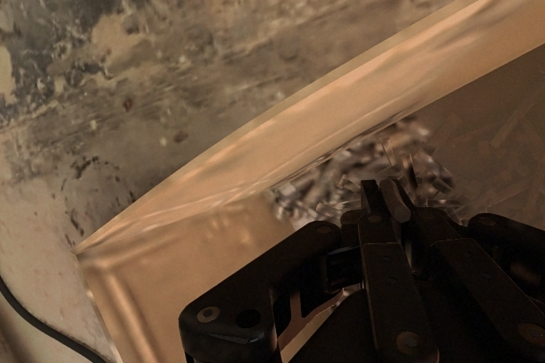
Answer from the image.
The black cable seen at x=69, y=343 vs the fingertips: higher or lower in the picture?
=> lower
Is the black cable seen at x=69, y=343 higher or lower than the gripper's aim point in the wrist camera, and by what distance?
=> 238 mm down
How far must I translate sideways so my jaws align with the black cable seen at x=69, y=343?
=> 296 mm to the left
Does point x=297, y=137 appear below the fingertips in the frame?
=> no
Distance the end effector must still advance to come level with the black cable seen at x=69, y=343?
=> ~137 mm
